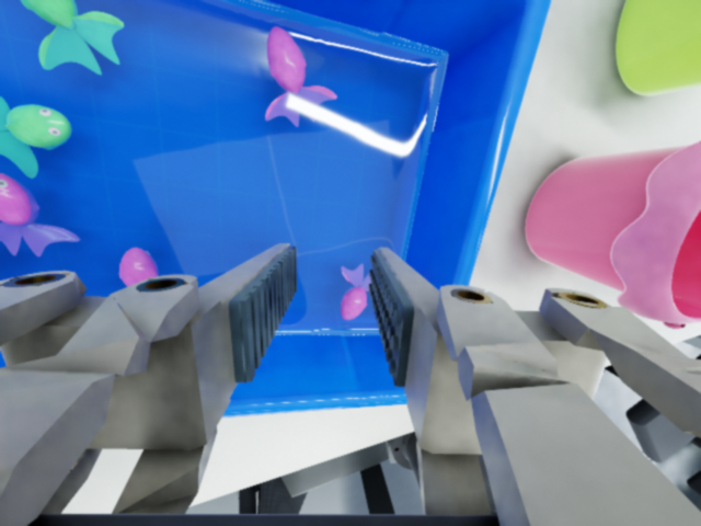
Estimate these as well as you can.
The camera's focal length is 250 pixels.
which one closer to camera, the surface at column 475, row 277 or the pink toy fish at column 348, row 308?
The pink toy fish at column 348, row 308, it seems.

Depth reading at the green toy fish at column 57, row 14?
Roughly 4 inches.

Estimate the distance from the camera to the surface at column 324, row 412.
Approximately 9 inches.

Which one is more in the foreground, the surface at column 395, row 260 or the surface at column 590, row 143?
The surface at column 395, row 260.

